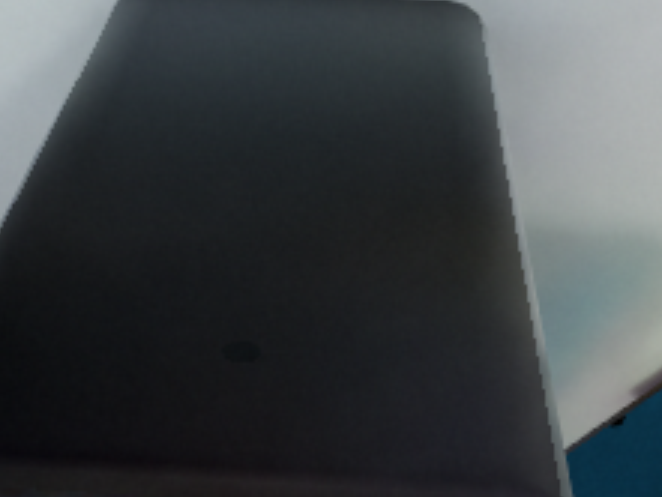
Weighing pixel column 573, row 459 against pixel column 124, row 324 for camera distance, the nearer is pixel column 124, row 324.
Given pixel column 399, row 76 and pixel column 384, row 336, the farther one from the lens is pixel column 399, row 76.
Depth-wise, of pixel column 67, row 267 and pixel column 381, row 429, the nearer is pixel column 381, row 429.
